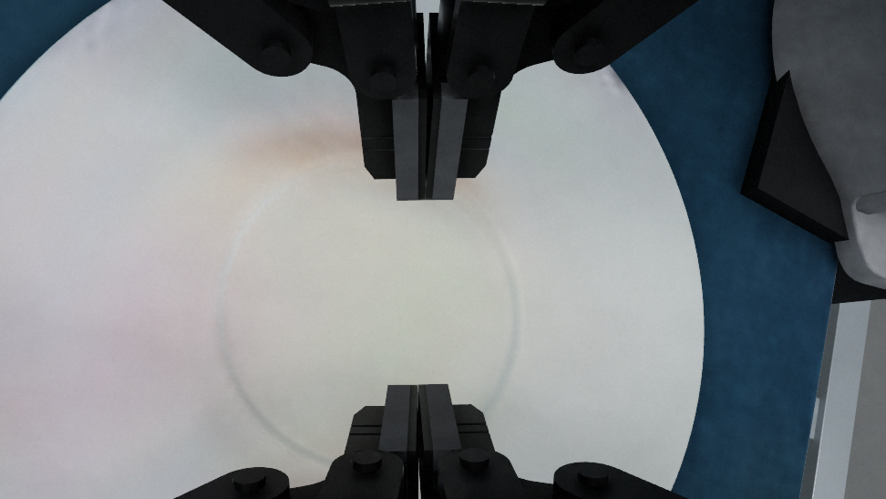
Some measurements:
**Question:** From the wrist camera, does point column 109, row 309 show up left or right of the gripper?
**Answer:** left

**Question:** How far is point column 412, row 220 in front of your fingers, counting only the direction they point in m? Number only.
**Answer:** 0.066

**Question:** What is the current distance between the fingertips and point column 334, row 378 in m? Number only.
**Answer:** 0.049

